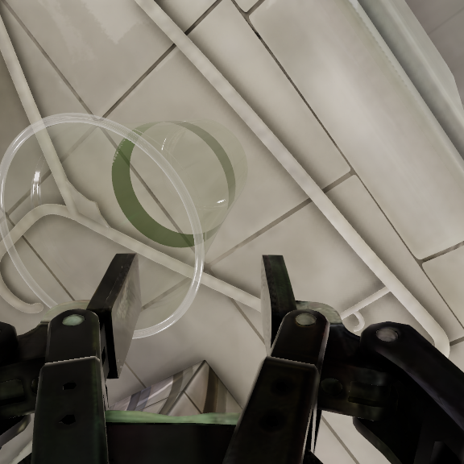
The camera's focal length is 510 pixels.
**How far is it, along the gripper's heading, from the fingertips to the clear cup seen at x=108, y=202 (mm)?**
99 millimetres

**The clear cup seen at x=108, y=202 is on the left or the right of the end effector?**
left

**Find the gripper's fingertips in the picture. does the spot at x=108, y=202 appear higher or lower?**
higher

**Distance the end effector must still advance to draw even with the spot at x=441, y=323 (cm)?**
8.7 centimetres

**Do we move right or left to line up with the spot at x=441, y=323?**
right

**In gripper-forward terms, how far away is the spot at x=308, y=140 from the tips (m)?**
0.115 metres

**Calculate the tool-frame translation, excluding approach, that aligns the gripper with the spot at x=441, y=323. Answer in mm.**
right: 126 millimetres / down: 75 millimetres

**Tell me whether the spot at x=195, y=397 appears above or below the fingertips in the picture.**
below

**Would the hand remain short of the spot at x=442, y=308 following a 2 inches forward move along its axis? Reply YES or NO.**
YES

